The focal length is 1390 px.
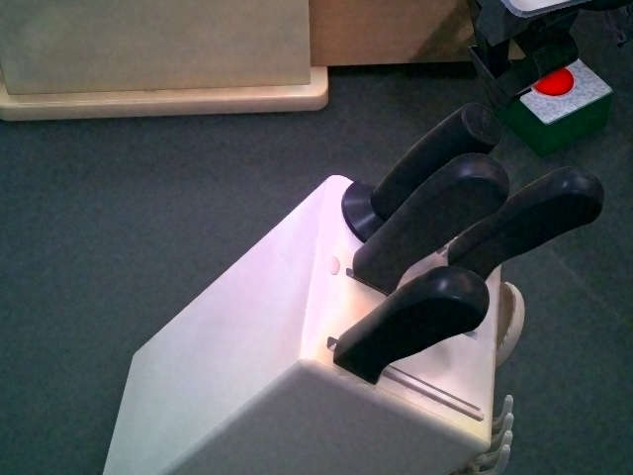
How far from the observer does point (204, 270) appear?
22.35 inches

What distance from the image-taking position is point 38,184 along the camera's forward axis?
0.599 metres

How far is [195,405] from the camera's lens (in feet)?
1.412

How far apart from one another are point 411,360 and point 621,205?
0.726 feet

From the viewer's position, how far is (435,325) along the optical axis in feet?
1.151

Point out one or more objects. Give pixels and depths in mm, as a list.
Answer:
- kitchen knife (486, 178): 368 mm

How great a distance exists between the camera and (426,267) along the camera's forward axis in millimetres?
417

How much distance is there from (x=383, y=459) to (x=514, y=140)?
0.241 meters

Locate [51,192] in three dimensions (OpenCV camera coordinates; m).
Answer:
(-0.113, -0.019, 0.596)

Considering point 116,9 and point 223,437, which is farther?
point 116,9

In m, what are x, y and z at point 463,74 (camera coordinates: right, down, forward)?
(0.067, -0.074, 0.637)

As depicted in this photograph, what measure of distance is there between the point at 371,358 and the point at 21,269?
0.791ft

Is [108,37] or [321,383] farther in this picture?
[108,37]

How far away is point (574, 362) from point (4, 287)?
22.9cm

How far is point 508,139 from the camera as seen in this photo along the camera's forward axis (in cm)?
61.1

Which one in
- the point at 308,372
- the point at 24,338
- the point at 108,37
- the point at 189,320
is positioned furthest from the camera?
the point at 108,37

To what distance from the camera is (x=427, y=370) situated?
0.397 meters

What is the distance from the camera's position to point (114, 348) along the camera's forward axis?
21.41 inches
